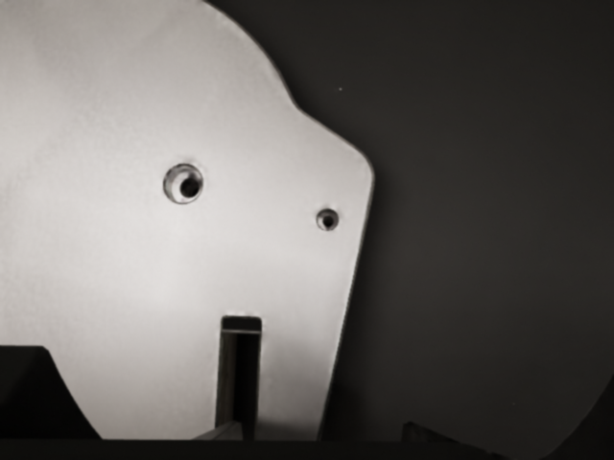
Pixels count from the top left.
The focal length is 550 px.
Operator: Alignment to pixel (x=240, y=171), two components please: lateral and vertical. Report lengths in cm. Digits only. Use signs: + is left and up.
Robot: (+3, +6)
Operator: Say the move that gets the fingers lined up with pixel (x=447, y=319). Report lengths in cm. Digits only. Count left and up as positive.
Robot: (-4, +1)
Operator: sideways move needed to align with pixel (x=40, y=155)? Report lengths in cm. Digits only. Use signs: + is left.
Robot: +9
